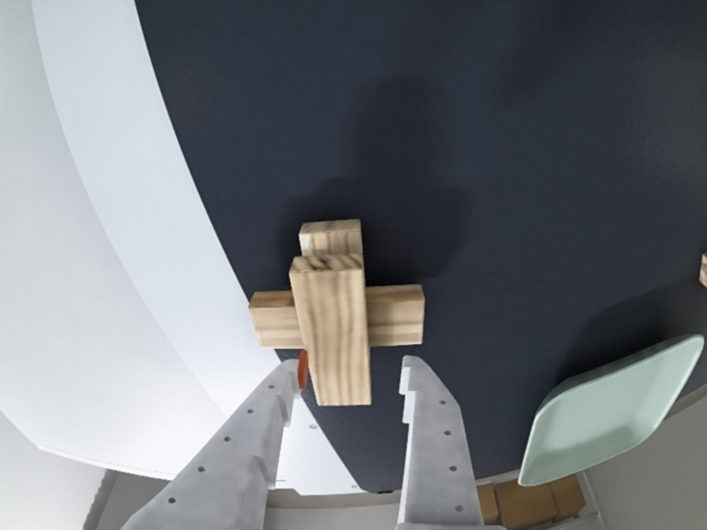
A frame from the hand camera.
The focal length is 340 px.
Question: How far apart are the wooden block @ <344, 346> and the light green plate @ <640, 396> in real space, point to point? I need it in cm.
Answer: The distance of the wooden block @ <344, 346> from the light green plate @ <640, 396> is about 24.2 centimetres.

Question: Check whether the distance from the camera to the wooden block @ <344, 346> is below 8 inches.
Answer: Yes

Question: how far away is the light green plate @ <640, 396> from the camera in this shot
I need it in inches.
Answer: The distance between the lens and the light green plate @ <640, 396> is 7.1 inches.

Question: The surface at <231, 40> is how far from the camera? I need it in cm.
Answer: In this image, the depth of the surface at <231, 40> is roughly 9.2 centimetres.

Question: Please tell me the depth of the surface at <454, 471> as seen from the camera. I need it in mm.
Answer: In this image, the depth of the surface at <454, 471> is roughly 58 millimetres.

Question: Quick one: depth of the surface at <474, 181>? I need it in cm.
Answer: Measured from the camera, the surface at <474, 181> is 11.5 centimetres away.

